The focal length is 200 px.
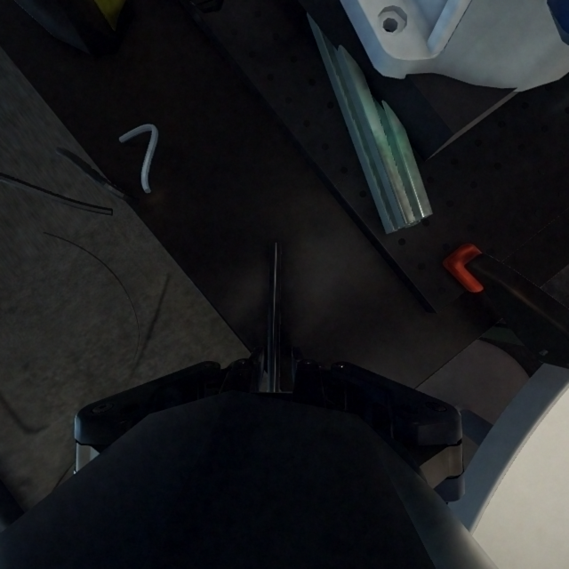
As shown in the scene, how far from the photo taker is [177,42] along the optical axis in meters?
0.184

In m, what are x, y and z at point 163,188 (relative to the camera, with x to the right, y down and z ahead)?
(-0.108, -0.086, 0.180)

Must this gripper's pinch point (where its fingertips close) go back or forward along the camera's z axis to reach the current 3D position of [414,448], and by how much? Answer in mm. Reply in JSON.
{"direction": "back", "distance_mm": 98}

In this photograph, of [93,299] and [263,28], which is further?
[93,299]

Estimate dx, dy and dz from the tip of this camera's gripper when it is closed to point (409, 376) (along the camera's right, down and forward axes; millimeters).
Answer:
(113, 19, 11)

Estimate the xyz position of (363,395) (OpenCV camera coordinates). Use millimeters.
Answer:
(40, 57, 104)

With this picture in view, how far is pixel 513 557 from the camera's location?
20.6 centimetres

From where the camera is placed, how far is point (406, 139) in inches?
5.52

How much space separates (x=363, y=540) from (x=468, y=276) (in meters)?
0.193

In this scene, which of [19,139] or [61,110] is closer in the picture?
[61,110]

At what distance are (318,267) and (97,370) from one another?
48.44 inches

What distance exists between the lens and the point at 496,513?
8.18 inches

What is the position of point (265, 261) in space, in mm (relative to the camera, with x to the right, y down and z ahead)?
(-17, -20, 177)

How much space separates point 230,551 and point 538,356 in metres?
0.244

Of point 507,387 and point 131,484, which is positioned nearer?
point 131,484

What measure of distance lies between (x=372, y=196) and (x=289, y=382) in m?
0.168

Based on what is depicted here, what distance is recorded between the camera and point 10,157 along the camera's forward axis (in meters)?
0.959

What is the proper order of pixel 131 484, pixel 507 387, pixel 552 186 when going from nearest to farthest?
pixel 131 484 < pixel 552 186 < pixel 507 387

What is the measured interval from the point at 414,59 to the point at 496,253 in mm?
151

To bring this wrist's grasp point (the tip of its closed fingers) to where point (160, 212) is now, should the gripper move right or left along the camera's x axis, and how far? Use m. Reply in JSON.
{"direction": "left", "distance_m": 0.104}

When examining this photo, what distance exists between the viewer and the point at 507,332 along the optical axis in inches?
6.66

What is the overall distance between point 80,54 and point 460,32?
0.298 metres

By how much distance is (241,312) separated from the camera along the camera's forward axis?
0.176 metres

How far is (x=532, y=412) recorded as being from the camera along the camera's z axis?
0.717 feet

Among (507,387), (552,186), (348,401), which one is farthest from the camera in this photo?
(507,387)

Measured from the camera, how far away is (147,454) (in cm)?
2.1

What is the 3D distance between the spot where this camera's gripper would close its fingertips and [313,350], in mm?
33
